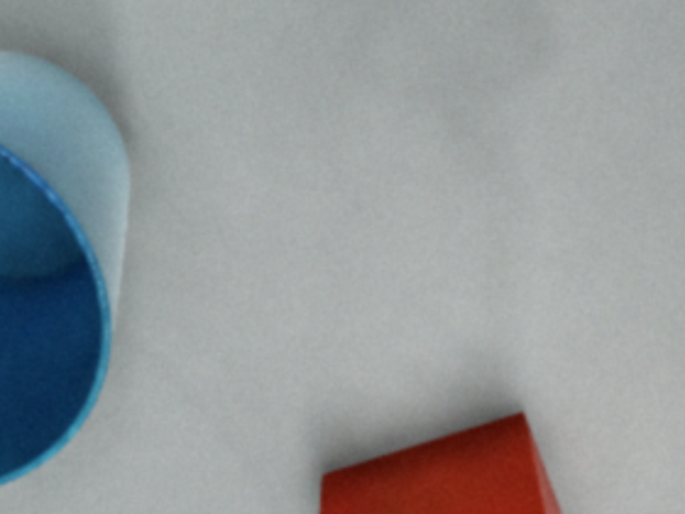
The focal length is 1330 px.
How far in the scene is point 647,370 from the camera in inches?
12.90

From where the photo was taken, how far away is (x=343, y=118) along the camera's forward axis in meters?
0.306

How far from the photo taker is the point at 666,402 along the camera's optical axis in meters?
0.331

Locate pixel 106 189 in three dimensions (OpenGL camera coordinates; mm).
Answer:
(-46, 13, -259)

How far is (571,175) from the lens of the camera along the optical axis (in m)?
0.310

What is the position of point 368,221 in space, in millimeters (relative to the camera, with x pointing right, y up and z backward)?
(6, 8, -315)

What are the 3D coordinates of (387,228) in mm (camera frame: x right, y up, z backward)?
(10, 6, -315)

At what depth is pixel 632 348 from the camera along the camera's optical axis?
1.068ft

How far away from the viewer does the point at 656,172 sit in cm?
30.9

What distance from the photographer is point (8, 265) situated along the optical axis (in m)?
0.316

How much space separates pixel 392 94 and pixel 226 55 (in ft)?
0.126

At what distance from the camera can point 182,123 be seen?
307mm

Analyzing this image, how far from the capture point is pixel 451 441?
0.331 meters
